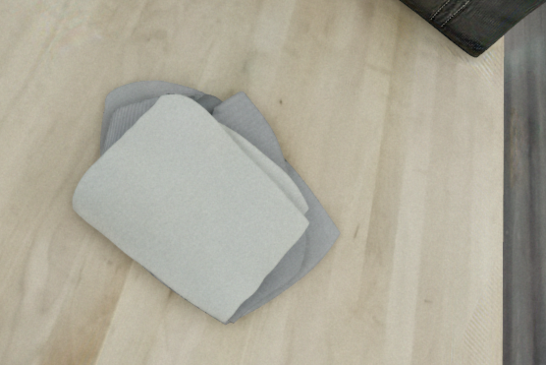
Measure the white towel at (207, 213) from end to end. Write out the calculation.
Real size ~ 18.7 cm
Edge pixels: (117, 140), (273, 267)
Size in the image = sqrt((273 - 117)**2 + (267 - 140)**2) = 201 px
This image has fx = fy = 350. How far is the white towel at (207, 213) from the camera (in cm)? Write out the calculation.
Depth = focal length * real size / size in the image = 350 * 18.7 / 201 = 32.6 cm
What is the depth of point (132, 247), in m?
0.32
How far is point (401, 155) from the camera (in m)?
0.50
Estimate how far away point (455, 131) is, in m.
0.56
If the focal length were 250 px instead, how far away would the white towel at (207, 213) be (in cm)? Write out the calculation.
Depth = focal length * real size / size in the image = 250 * 18.7 / 201 = 23.3 cm
